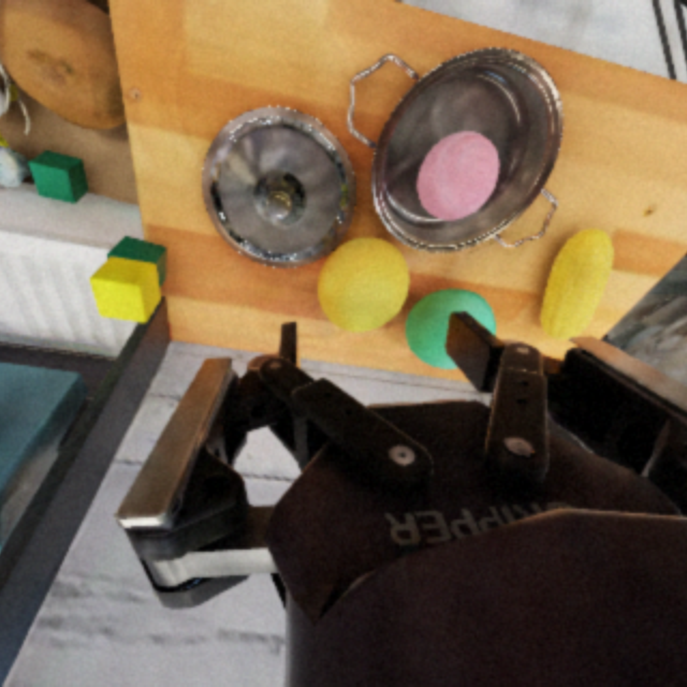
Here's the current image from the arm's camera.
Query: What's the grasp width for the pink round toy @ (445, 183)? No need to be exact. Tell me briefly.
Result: Somewhere near 0.04 meters.
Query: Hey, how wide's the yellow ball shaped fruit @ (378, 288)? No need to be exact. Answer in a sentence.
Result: That'd be about 0.06 meters.
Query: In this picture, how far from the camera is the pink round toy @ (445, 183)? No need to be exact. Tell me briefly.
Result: Around 0.17 meters.
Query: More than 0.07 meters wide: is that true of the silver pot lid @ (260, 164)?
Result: Yes
